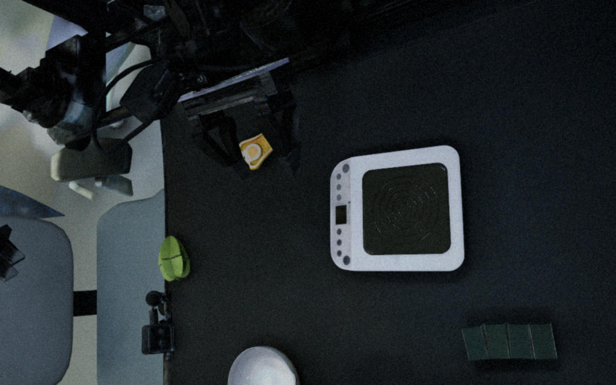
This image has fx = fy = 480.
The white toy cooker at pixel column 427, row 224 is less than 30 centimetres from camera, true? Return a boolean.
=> false
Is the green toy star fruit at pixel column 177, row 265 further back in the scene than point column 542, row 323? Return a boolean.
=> true
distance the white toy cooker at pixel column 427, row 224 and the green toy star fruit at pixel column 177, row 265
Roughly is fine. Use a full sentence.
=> distance from the white toy cooker at pixel column 427, row 224 to the green toy star fruit at pixel column 177, row 265 is roughly 42 centimetres
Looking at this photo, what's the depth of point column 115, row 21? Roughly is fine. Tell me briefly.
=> Point column 115, row 21 sits 105 centimetres from the camera.
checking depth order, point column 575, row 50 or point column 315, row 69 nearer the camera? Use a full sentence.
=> Out of point column 575, row 50 and point column 315, row 69, closest to the camera is point column 575, row 50.
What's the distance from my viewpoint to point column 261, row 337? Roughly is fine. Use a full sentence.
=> From where the picture was taken, point column 261, row 337 is about 72 centimetres away.
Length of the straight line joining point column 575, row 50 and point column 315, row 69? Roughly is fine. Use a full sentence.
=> Between point column 575, row 50 and point column 315, row 69, the distance is 35 centimetres.
